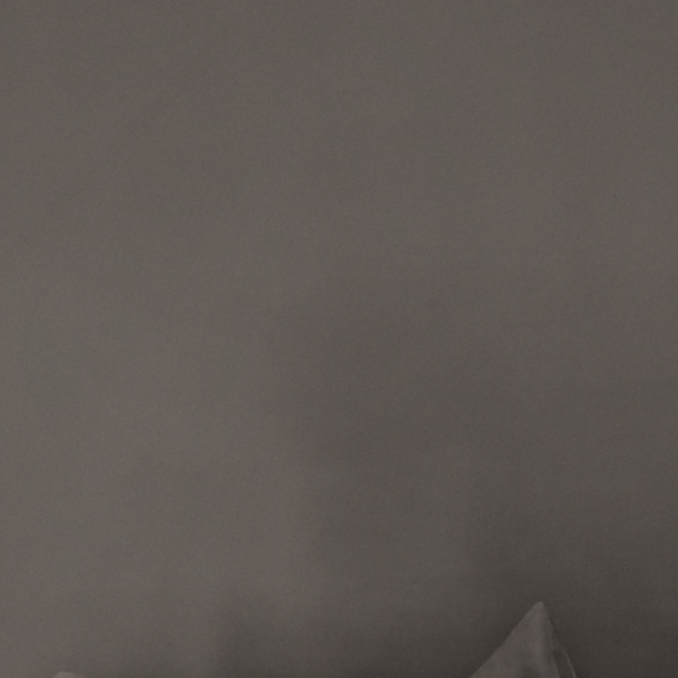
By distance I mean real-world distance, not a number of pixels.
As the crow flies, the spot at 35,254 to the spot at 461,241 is 2.6 inches.
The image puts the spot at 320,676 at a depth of 6.3 inches.
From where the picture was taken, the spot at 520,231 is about 7.0 inches away.
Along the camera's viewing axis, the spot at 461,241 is 6.9 inches out.
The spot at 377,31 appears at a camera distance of 7.2 inches.
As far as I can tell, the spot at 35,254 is 6.8 inches from the camera.
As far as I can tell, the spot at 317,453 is 6.6 inches from the camera.
